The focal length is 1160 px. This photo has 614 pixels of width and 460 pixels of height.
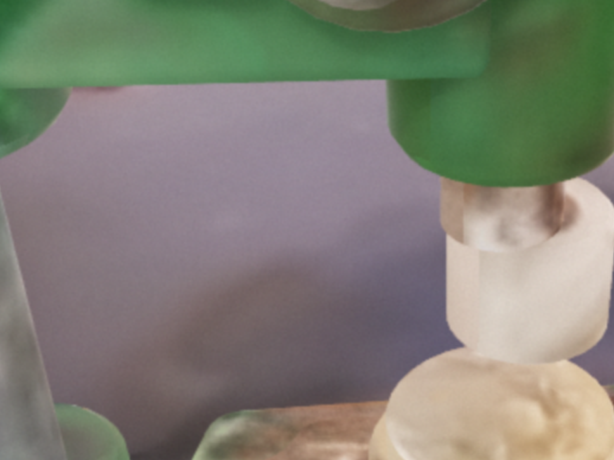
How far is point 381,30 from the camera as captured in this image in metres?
0.17

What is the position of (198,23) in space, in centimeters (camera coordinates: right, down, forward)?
(-1.6, -3.1, 17.9)

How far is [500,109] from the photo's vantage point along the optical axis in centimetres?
18.4

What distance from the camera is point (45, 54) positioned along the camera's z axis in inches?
7.22

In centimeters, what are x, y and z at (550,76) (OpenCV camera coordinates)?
(3.8, -2.4, 18.1)

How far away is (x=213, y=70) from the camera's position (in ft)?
0.60

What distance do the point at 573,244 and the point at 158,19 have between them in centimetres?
8.4

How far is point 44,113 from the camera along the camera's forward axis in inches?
7.85

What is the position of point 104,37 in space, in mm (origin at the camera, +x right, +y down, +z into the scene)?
(-31, -29, 181)

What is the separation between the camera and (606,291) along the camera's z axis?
0.719 feet

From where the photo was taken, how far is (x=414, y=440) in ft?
0.81

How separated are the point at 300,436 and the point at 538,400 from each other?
75 mm

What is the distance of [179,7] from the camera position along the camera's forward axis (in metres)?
0.18

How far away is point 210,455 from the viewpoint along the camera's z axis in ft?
1.00

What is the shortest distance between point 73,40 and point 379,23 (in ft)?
0.16
